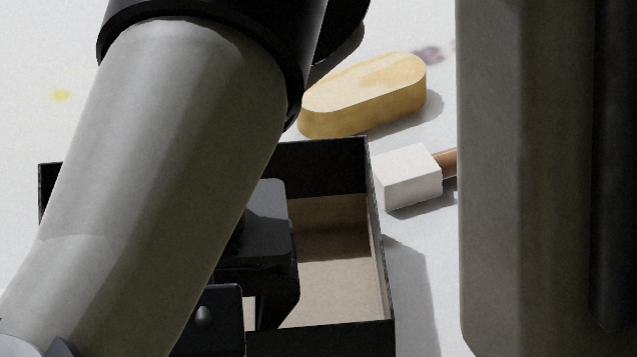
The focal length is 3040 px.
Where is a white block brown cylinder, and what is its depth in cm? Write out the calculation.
Location: (395, 171)
Edge pixels: (398, 149), (414, 203)
Apparent span = sqrt((414 - 398)^2 + (203 - 149)^2) = 56 px
Actual span ≈ 3.6 cm
Distance = focal length * actual span / apparent span = 3040 * 3.6 / 56 = 195.4 cm
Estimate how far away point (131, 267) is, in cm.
116.4
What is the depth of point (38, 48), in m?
1.965
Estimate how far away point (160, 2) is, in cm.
121.9
